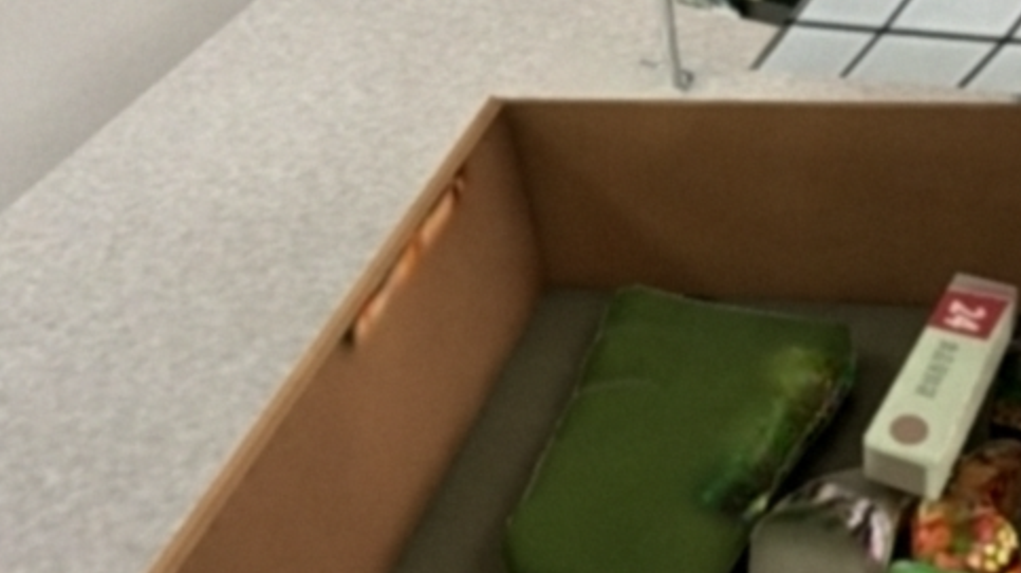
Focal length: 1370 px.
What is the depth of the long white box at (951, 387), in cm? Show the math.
Physical size ≈ 4.2 cm
Edge pixels: (903, 365), (982, 401)
Size in the image = sqrt((982 - 903)^2 + (401 - 365)^2) = 87 px
Depth = focal length * physical size / size in the image = 1370 * 4.2 / 87 = 66.1 cm
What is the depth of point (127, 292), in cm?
151.5
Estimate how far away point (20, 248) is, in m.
1.626
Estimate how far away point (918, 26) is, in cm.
60.9
